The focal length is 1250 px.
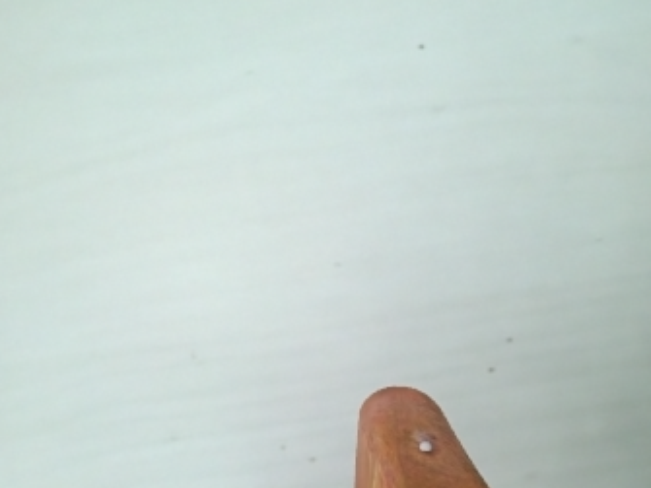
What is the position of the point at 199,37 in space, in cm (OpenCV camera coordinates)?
(-2.9, -4.8, 29.0)

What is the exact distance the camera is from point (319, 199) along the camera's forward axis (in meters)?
0.287

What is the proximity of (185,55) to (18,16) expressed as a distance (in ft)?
0.131

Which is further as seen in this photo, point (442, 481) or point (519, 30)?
point (519, 30)

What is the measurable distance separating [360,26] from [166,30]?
4.5 cm

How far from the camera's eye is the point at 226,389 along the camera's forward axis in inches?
10.98

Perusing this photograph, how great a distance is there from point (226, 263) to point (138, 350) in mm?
28

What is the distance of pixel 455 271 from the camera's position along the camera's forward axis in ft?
0.941

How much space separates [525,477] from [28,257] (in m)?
0.122

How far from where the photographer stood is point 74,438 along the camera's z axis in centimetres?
27.5

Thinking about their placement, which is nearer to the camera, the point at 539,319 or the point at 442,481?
the point at 442,481

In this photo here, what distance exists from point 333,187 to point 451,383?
5.2 cm

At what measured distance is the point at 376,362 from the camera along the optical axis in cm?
28.3

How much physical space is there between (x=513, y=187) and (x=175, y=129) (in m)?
0.079

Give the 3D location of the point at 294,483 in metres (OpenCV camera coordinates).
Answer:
(-0.007, 0.053, 0.277)

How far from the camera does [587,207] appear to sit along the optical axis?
0.291m

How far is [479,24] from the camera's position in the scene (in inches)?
11.64

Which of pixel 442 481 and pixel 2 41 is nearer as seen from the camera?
pixel 442 481

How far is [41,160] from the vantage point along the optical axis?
283 millimetres

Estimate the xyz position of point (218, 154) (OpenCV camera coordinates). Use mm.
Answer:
(-24, -20, 286)

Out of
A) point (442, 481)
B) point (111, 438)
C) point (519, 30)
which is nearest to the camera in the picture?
point (442, 481)

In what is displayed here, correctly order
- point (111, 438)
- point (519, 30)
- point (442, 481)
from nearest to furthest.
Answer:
point (442, 481) → point (111, 438) → point (519, 30)

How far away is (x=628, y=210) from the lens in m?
0.292
